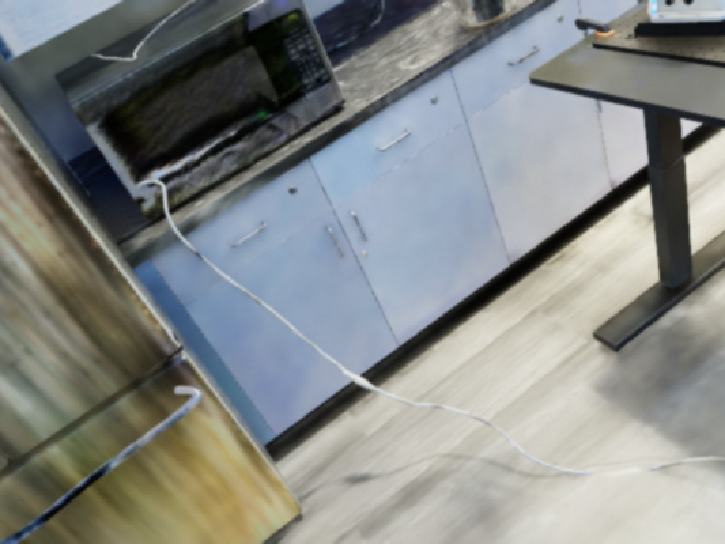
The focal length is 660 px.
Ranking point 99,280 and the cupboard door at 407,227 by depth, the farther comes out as the cupboard door at 407,227.
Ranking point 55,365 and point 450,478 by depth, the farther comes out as point 450,478.
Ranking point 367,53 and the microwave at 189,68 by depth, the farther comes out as point 367,53.
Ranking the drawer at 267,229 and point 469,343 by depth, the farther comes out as point 469,343.
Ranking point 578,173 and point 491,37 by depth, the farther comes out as point 578,173.
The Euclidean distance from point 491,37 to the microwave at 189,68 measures 0.85 metres.
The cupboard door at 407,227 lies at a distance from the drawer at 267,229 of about 0.45 metres.
